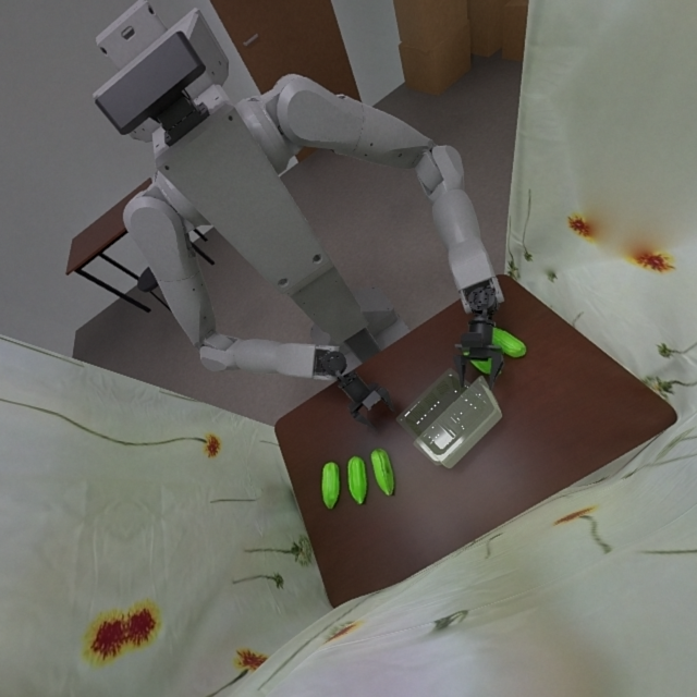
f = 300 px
The clear plastic box at (x=448, y=429) and the green bitter melon at (x=384, y=481) are 11.2 inches apart.
Measured from the camera, point (x=402, y=347) is 40.7 inches away.
The green bitter melon at (x=384, y=481) lies at roughly 32.7 inches from the camera.
Looking at the clear plastic box at (x=448, y=429) and point (x=302, y=439), the camera sits closer to the clear plastic box at (x=448, y=429).
